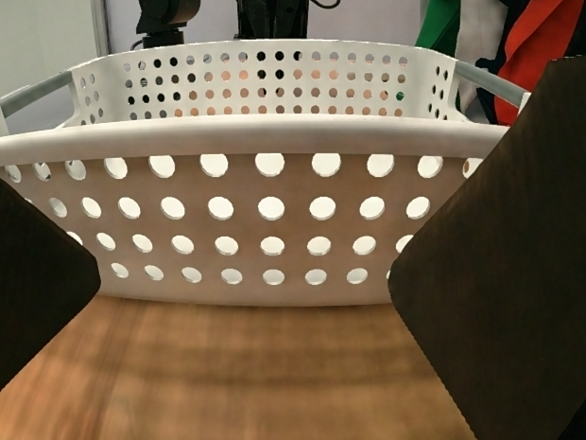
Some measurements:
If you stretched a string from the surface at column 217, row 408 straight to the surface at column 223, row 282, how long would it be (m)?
0.046 m
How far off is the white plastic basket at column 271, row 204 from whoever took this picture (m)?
0.185 m
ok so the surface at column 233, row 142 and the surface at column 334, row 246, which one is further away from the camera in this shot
The surface at column 334, row 246
